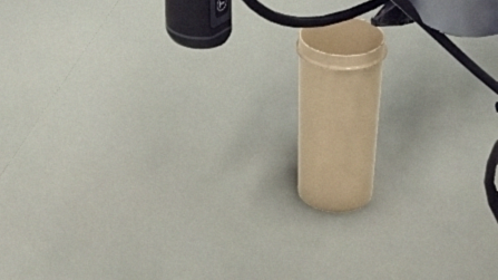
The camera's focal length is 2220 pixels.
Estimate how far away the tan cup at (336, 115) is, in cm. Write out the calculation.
Real size ≈ 5.2 cm
Opposite edges: (298, 116), (378, 114)
Size in pixels = sqrt((378 - 298)^2 + (116 - 114)^2) = 80 px
Distance from the camera = focal length * real size / size in pixels = 2220 * 5.2 / 80 = 144.3 cm
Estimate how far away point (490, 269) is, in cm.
139.5
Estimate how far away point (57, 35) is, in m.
1.686
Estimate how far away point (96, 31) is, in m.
1.690
